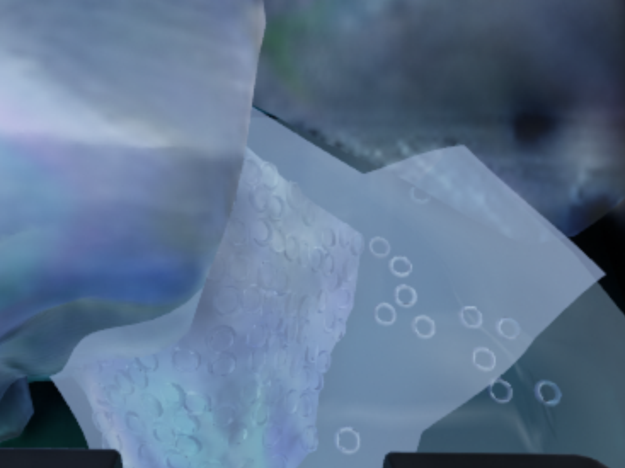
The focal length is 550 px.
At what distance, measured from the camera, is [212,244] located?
8.0cm

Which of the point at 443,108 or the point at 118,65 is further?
the point at 443,108

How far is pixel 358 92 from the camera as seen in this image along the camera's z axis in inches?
7.63

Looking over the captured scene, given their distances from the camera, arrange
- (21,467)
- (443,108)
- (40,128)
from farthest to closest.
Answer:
(443,108) → (40,128) → (21,467)

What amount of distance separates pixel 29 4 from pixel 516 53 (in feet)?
0.526

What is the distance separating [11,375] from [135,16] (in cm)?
11.0

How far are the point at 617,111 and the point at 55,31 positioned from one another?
0.601 ft

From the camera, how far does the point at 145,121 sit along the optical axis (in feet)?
0.241

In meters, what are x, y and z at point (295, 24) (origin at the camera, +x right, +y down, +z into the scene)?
(-0.007, -0.075, 0.197)

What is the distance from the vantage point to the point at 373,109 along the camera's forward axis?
0.642 feet

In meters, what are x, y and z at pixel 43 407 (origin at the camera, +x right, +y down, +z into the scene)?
(-0.085, 0.055, 0.166)

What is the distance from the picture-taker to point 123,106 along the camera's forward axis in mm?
72

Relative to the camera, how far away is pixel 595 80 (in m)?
0.194

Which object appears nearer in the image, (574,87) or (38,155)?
(38,155)

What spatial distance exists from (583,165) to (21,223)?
0.184 metres

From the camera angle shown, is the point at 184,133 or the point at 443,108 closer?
the point at 184,133

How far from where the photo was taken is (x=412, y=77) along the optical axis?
188 mm

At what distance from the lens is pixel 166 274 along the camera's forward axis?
8.1cm

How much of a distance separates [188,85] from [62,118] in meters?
0.021

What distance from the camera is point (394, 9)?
0.600 feet

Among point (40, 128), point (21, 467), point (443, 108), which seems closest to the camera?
point (21, 467)

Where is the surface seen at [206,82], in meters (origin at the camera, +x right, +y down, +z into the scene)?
(-0.017, -0.024, 0.084)
